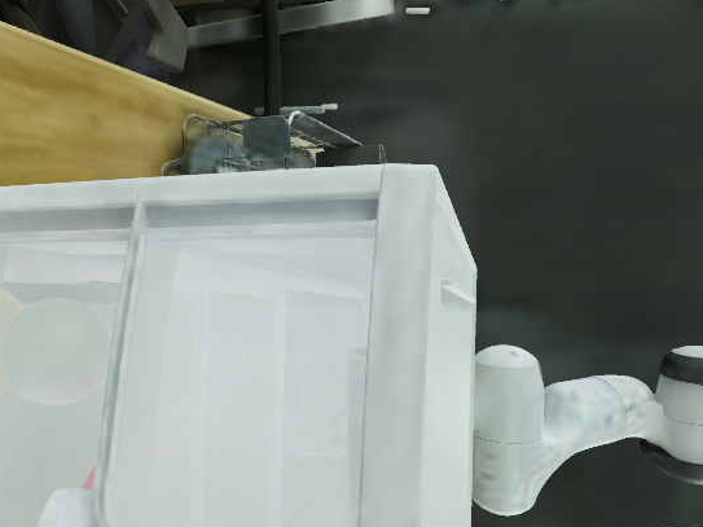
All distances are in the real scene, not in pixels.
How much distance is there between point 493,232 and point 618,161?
246 millimetres

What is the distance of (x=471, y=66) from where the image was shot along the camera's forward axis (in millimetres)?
1093

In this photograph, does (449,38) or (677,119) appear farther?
(449,38)

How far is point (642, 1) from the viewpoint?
101.8 centimetres

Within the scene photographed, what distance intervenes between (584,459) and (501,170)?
23.84 inches

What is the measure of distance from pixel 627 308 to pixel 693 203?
21.4 cm

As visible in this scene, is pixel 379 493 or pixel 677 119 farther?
pixel 677 119

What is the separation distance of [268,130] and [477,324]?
29.60 inches

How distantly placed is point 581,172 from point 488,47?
29.9cm

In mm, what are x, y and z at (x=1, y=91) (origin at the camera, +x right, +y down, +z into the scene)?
(-240, -117, 354)

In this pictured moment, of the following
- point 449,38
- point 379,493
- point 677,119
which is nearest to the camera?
point 379,493

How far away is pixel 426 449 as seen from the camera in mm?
155

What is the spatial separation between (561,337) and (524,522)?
409 millimetres

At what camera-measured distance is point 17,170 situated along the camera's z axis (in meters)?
0.363

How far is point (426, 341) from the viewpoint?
131 mm

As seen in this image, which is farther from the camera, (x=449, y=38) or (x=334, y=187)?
(x=449, y=38)

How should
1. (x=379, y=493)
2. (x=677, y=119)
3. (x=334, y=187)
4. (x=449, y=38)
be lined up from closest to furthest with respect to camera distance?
(x=379, y=493), (x=334, y=187), (x=677, y=119), (x=449, y=38)

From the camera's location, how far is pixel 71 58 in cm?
41.8

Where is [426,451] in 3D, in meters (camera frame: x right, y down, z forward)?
(0.021, 0.056, 0.155)

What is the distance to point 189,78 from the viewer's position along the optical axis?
1246 mm

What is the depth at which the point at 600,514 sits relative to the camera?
1100mm

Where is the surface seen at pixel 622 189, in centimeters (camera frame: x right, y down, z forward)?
(49.3, -13.0, 104.8)

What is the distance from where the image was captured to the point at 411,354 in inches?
5.12
